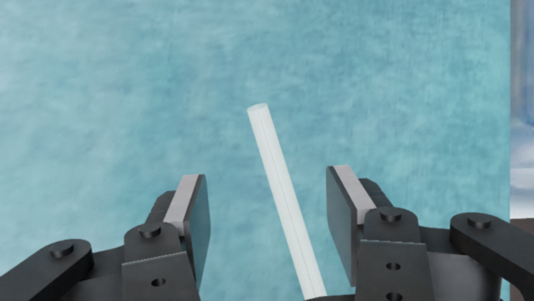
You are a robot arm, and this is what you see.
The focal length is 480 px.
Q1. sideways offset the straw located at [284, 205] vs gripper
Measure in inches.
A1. right by 0.4 inches

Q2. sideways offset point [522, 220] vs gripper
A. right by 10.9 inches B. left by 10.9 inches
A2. A

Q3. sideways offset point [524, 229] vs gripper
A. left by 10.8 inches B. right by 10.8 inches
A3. B

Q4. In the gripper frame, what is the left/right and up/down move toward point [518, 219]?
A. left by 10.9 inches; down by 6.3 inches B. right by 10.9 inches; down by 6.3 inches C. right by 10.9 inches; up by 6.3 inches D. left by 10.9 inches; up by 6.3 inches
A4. B

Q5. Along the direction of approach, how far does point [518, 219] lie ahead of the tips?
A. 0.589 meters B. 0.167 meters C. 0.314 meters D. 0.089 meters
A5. C

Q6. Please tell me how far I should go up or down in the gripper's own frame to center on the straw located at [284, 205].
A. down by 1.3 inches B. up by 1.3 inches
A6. A

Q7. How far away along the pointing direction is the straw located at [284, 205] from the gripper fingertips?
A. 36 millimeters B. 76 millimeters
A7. B

